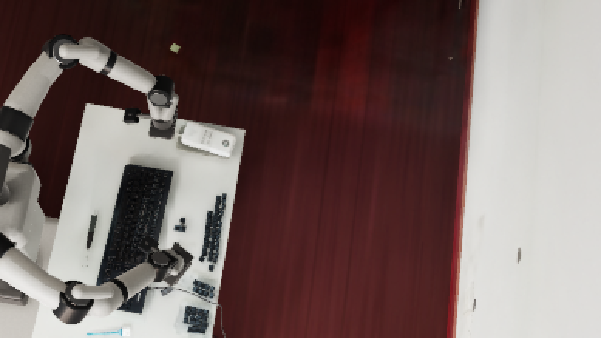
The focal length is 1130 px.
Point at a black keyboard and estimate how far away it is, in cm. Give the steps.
Position in the image: (118, 247)
Edge pixels: (111, 222), (158, 233)
Span in pixels = √((158 - 111)² + (233 - 222)²) = 48 px
Actual span ≈ 14.1 cm
Distance = focal length × actual span / span in pixels = 1130 × 14.1 / 48 = 331.9 cm
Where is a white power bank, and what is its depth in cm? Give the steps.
Position in the image: (200, 139)
Edge pixels: (184, 131), (233, 147)
Span in pixels = √((233 - 184)² + (147 - 131)²) = 52 px
Actual span ≈ 15.0 cm
Distance = focal length × actual span / span in pixels = 1130 × 15.0 / 52 = 326.0 cm
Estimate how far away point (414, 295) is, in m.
3.883
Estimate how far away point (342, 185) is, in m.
4.029
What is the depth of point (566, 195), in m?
2.576
